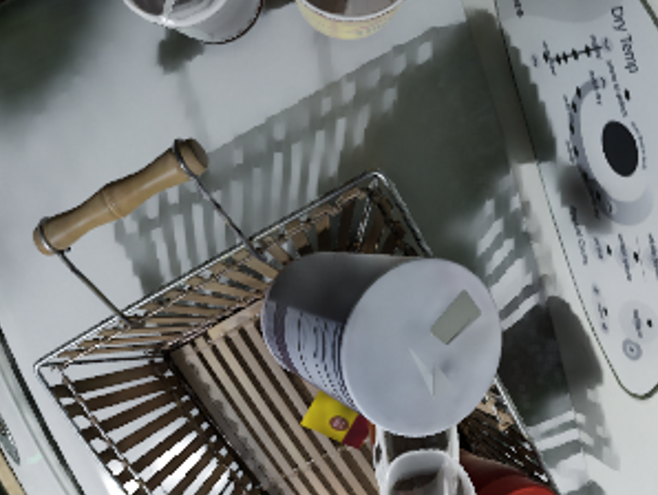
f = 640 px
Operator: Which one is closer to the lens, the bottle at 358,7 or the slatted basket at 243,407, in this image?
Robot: The bottle
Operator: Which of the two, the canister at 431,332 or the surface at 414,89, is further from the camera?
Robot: The surface at 414,89
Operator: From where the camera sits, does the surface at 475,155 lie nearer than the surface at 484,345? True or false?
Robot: False
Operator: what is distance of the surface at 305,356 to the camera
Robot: Approximately 32.4 cm
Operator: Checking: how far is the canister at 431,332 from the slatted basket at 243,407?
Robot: Approximately 23.2 cm
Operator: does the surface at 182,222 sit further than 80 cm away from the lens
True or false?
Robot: False
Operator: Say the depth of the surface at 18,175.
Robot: Approximately 45.0 cm
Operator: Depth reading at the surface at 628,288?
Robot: Approximately 37.0 cm
